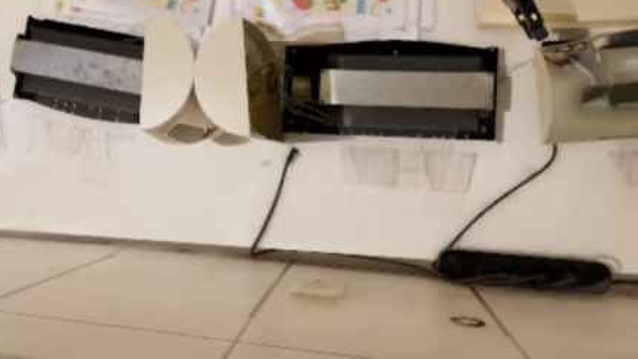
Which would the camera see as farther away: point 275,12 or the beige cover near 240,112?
Point 275,12.
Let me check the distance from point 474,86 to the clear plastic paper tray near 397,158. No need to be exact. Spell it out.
Eighteen centimetres.
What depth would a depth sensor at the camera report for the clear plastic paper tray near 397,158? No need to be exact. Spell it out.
One hundred fifteen centimetres.
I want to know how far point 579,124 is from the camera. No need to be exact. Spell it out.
One hundred ten centimetres.
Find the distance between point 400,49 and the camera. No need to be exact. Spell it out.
One hundred seventeen centimetres.
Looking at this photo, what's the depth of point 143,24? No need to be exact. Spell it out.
One hundred twenty-three centimetres.
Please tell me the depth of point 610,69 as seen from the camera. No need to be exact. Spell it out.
One hundred eight centimetres.
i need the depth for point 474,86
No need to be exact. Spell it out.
One hundred eleven centimetres.
